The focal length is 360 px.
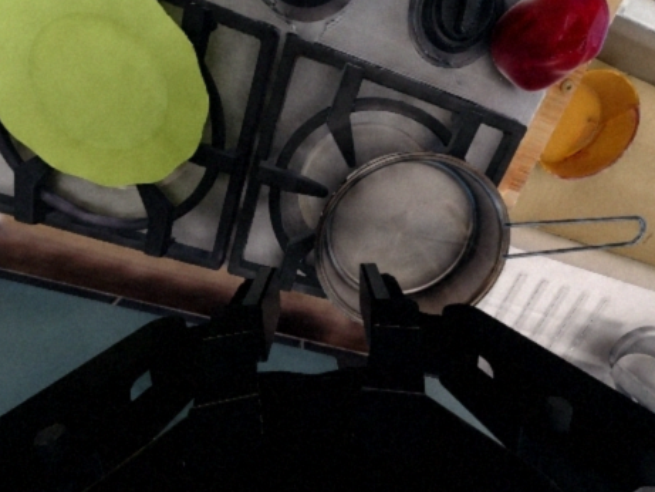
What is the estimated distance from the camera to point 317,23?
0.179 m

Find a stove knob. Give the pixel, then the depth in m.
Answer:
(461,13), 0.160 m

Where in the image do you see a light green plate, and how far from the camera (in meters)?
(115, 91), 0.167 meters

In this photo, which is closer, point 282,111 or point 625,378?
point 282,111

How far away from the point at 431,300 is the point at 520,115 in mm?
116

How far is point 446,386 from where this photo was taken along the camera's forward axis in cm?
11.1

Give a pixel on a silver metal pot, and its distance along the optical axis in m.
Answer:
(449, 202), 0.198 m

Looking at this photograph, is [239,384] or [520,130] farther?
[520,130]

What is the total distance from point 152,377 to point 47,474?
3.7cm

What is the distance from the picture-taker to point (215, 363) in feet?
0.268

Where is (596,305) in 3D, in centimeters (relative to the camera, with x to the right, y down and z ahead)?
(20.2, 4.4, 26.5)

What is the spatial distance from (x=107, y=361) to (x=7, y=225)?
202mm

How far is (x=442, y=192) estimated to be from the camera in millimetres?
195

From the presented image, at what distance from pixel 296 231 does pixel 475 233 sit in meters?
0.105

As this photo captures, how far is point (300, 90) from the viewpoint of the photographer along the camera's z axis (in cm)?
19.2

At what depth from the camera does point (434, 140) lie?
203 mm

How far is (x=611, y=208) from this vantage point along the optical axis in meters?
0.335

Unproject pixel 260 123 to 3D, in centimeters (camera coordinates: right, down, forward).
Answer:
(-3.6, -6.7, 19.8)

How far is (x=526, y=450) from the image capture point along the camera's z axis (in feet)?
0.243
